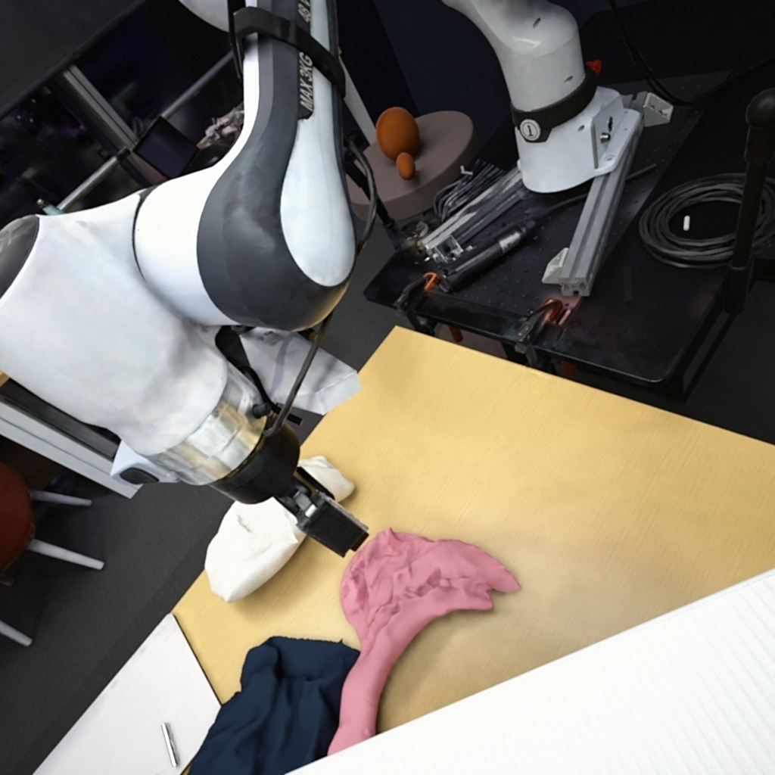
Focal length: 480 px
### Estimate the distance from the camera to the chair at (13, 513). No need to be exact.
175 cm.

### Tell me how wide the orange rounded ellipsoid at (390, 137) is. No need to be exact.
10 cm.

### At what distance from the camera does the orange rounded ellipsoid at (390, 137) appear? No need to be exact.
117 cm.

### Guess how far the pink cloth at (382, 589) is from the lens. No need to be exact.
58 cm.

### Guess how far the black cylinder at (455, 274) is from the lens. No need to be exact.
83 cm.

